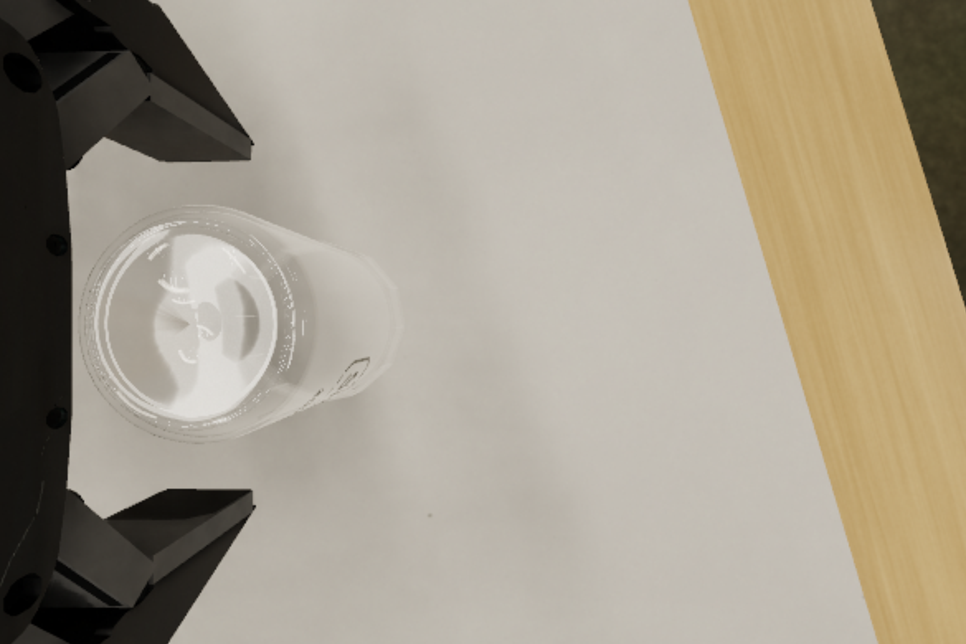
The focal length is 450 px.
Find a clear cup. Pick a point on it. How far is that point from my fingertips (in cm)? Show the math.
Where the fingertips would meet: pixel (247, 324), depth ≈ 15.2 cm
Clear cup: pixel (202, 294), depth ≈ 13.1 cm
Ahead = object depth − fingertip depth = 13.1 − 15.2 = -2.1 cm
Right of the fingertips ≈ -0.1 cm
Down from the fingertips ≈ -0.9 cm
Distance = √(ahead² + right² + down²) = √((-2.1)² + (-0.1)² + (-0.9)²) = 2.3 cm
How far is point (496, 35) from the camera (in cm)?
22.7
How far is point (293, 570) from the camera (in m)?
0.228
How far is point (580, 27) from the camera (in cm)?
22.6
